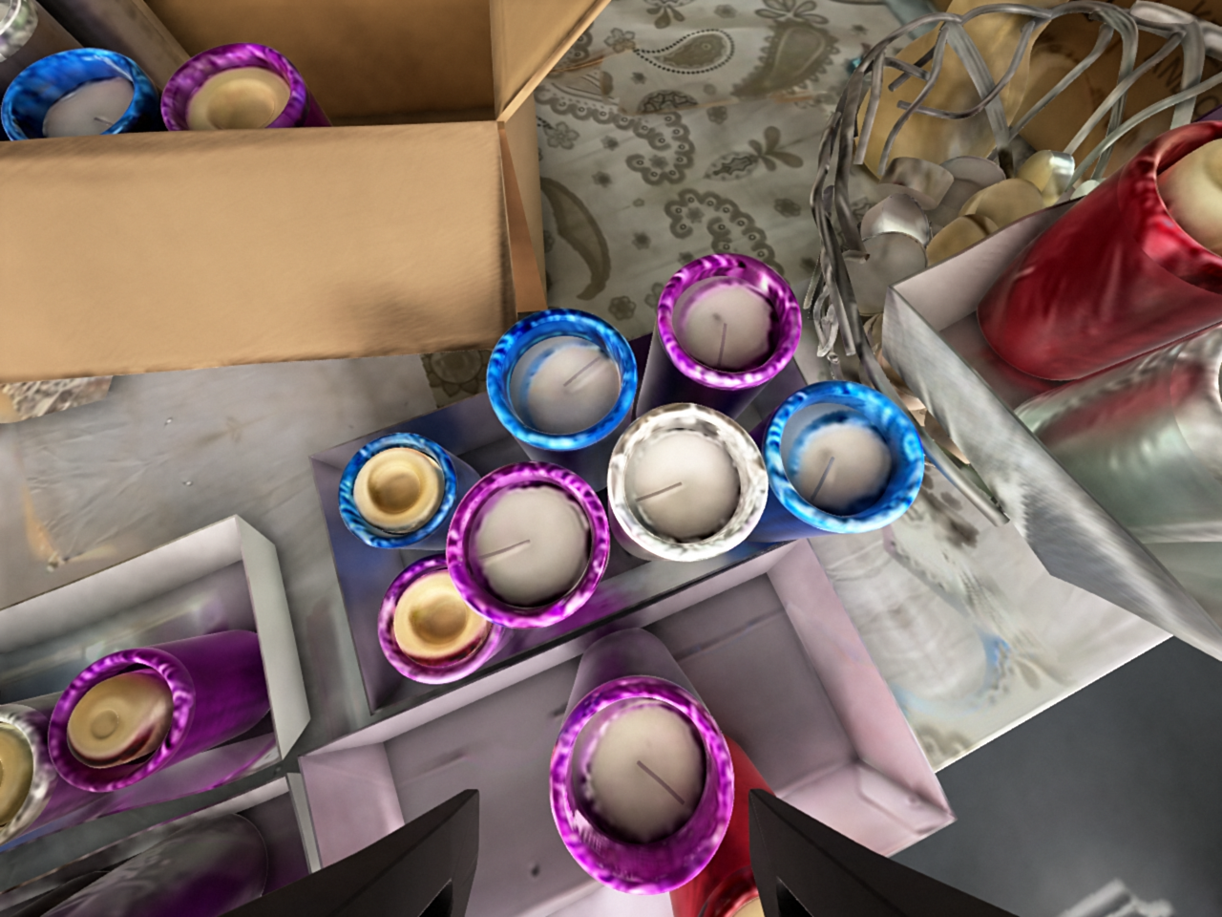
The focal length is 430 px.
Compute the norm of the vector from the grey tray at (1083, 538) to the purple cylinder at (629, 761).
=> 14.2 centimetres
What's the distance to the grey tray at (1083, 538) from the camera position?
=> 11.9 centimetres
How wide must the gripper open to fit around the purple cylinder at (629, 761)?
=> 5.0 centimetres
